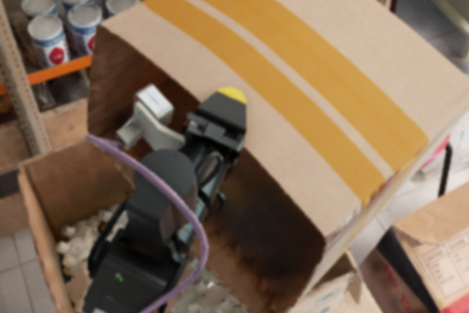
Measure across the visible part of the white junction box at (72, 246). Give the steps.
Real size ≈ 7.8 cm
Endpoints: (60, 251), (95, 237)
Size in pixels = √((95 − 60)² + (251 − 237)²) = 38 px
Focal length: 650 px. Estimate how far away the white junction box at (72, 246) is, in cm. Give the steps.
Depth = focal length × real size ÷ size in pixels = 650 × 7.8 ÷ 38 = 133.4 cm
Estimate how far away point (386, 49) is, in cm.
86.7
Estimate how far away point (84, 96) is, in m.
1.970
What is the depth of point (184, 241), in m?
0.645
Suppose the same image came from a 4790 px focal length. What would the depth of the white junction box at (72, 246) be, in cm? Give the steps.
Depth = focal length × real size ÷ size in pixels = 4790 × 7.8 ÷ 38 = 983.2 cm
